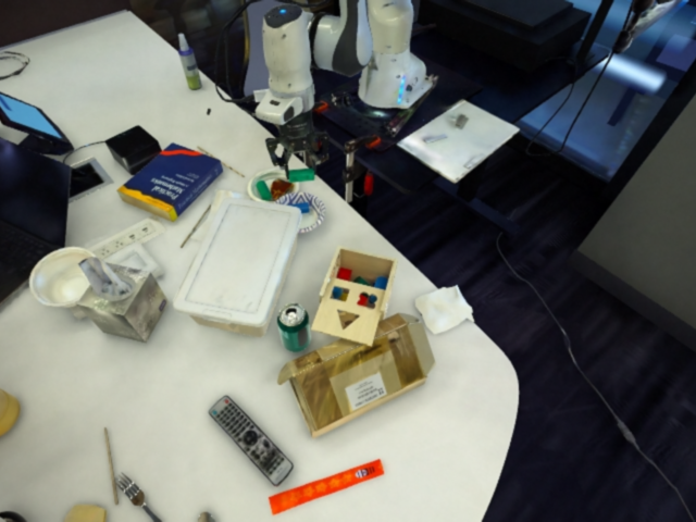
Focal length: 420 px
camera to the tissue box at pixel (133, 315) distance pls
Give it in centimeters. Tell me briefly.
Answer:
The tissue box at pixel (133, 315) sits about 87.7 centimetres away.
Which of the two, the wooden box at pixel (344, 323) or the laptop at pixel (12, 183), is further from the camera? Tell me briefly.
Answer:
The laptop is further away.
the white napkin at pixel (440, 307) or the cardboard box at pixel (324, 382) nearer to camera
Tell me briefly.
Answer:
The cardboard box is the nearer one.
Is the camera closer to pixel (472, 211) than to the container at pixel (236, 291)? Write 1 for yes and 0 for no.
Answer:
0
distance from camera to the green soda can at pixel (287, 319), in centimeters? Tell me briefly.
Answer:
Roughly 86.4 centimetres.
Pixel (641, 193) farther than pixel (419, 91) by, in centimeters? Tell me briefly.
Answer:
Pixel (641, 193) is farther by 42.7 centimetres.
